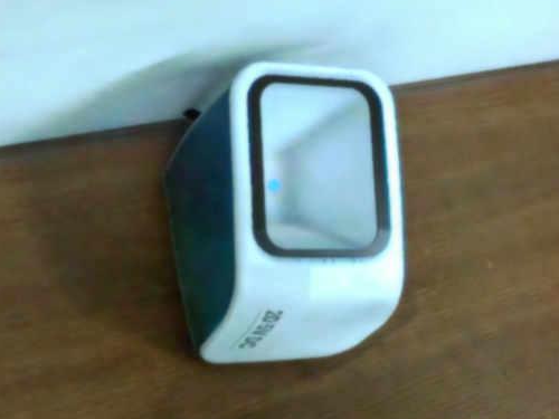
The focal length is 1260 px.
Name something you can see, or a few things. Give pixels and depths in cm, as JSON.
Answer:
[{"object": "barcode scanner", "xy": [281, 278], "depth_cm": 53.9}]

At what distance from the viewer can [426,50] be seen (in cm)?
68.9

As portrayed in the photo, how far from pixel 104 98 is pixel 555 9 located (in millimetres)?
283

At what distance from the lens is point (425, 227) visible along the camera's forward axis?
68.2 centimetres

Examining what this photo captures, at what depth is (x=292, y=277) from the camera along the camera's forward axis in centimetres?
54.3

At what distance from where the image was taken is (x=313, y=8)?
1.869ft

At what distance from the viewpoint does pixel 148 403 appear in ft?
1.795

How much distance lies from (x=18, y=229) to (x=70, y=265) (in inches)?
1.12

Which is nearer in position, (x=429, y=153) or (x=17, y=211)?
(x=17, y=211)

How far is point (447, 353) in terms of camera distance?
0.650 m

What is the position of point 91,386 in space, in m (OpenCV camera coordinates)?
(-0.080, 0.075, 0.537)

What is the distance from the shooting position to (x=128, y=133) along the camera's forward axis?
0.607 m

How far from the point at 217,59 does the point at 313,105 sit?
4.9 centimetres

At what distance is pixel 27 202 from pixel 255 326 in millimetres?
117

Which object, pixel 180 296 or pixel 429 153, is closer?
pixel 180 296

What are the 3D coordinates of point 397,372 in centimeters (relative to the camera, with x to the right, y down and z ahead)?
(5.7, 8.0, 62.7)

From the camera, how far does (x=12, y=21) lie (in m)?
0.462
